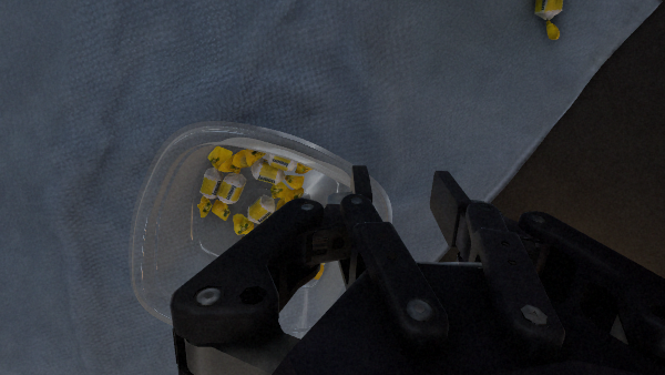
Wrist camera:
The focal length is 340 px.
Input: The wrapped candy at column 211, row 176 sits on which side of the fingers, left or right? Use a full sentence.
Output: From the hand's current position, the wrapped candy at column 211, row 176 is to the left.
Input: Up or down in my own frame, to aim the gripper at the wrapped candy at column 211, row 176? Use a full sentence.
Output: In the gripper's frame, the vertical direction toward the wrapped candy at column 211, row 176 is down.
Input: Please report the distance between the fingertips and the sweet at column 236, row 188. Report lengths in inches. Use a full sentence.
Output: The distance separating the sweet at column 236, row 188 from the fingertips is 5.7 in.
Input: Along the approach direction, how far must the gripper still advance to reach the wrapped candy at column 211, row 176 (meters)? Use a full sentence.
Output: Along the gripper's pointing direction, the wrapped candy at column 211, row 176 lies ahead of the fingertips by 0.082 m.
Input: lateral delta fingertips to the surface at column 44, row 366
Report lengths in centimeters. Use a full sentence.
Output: Measured sideways from the fingers, the position of the surface at column 44, row 366 is 33.0 cm left.
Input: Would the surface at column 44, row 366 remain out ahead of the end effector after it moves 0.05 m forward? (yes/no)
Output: yes
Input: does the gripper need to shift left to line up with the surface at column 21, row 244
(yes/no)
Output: yes
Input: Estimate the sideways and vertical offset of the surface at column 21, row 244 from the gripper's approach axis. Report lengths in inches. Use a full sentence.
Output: The alignment correction needed for the surface at column 21, row 244 in the gripper frame is 12.0 in left and 3.8 in down.
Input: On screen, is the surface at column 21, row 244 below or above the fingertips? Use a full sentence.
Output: The surface at column 21, row 244 appears below the fingertips in the picture.
